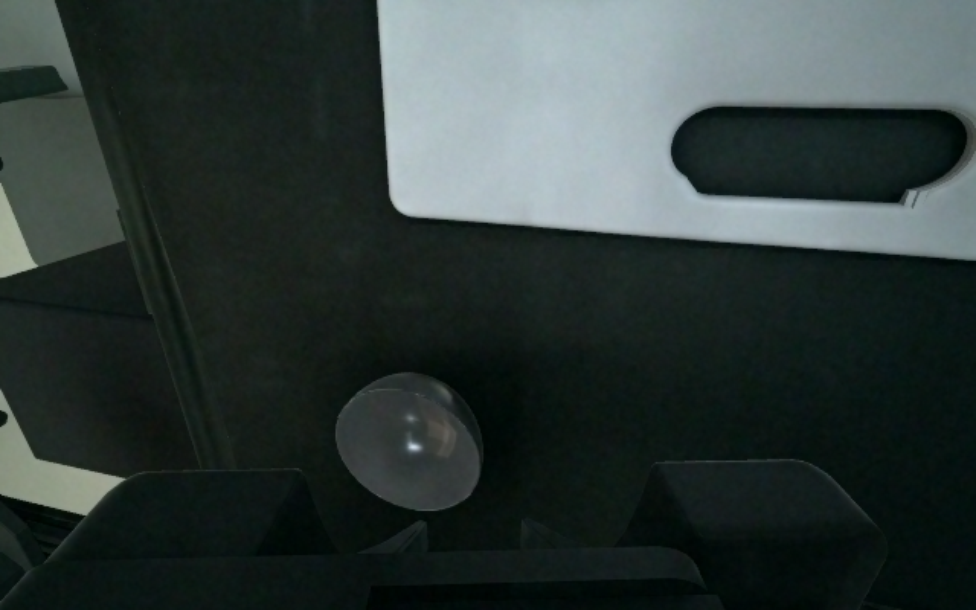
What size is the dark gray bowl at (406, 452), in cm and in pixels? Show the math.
Physical span ~ 6.4 cm
Edge pixels: (361, 390), (467, 496)
Span in the image = sqrt((467 - 361)**2 + (496 - 390)**2) = 150 px
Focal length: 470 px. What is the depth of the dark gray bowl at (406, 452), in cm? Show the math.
Depth = focal length * physical span / span in the image = 470 * 6.4 / 150 = 20.1 cm
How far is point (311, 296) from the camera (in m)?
0.209
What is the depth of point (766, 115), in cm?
14.3
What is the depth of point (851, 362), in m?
0.167
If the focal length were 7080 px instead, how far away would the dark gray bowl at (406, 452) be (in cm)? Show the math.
Depth = focal length * physical span / span in the image = 7080 * 6.4 / 150 = 302.1 cm
